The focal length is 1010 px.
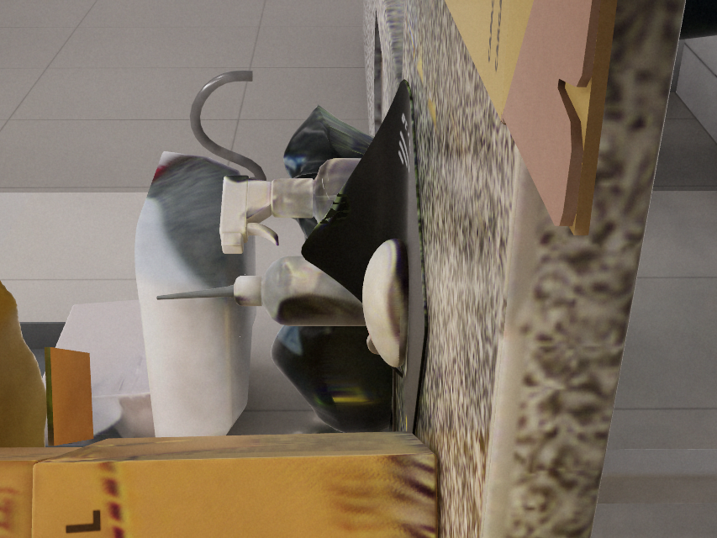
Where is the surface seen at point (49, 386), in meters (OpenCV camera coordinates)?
(-0.157, 0.060, 0.513)

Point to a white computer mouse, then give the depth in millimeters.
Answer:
(386, 280), 689 millimeters

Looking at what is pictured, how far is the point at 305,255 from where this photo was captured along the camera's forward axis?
779 millimetres

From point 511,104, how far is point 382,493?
290mm

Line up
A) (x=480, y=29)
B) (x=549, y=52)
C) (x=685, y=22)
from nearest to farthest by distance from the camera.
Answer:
1. (x=549, y=52)
2. (x=480, y=29)
3. (x=685, y=22)

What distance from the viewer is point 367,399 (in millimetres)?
913

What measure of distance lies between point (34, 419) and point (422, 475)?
0.452m

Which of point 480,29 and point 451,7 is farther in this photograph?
point 451,7

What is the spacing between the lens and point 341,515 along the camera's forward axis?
1.655ft

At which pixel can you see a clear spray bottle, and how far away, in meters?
(333, 176), 0.764 meters

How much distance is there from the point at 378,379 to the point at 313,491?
40.5cm

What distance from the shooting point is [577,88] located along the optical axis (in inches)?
7.91

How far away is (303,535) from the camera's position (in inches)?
19.81

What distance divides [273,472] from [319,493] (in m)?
0.025

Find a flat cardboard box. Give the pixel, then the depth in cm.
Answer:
[535, 50], 23.3 cm

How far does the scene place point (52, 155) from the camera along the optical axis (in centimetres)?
198.9

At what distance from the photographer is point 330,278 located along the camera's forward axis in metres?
0.807

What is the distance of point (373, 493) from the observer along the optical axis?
506 millimetres

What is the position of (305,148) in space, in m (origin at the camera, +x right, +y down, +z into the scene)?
(-0.050, -0.113, 0.951)

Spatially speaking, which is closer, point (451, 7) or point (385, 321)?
point (451, 7)
